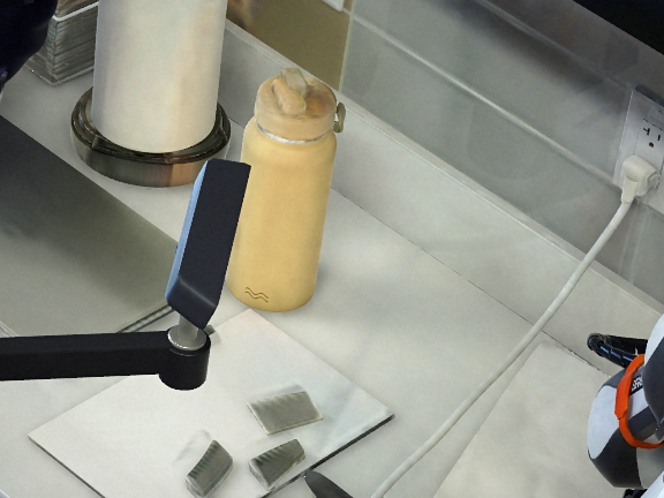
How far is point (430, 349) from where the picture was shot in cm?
279.9

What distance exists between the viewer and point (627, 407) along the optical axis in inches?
87.35

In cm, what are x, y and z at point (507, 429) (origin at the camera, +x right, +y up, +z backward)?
(17.1, -17.5, -269.8)

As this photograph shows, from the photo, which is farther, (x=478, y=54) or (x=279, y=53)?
(x=279, y=53)

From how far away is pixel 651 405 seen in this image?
1907mm

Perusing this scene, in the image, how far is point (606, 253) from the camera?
2.758 metres

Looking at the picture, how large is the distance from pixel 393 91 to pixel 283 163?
23.4 cm

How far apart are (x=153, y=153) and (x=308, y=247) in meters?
0.246

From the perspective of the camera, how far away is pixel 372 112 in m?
2.922

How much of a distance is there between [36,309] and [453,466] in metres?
0.441

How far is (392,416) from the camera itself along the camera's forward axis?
2.706 meters

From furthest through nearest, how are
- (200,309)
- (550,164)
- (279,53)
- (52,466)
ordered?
(279,53) > (550,164) > (52,466) > (200,309)

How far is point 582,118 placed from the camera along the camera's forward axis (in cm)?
271.1

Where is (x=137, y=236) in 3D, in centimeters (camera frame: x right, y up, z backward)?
(-19.9, 1.2, -285.2)

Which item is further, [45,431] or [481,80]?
[481,80]

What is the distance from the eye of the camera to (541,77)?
2.729m

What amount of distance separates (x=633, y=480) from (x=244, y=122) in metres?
0.909
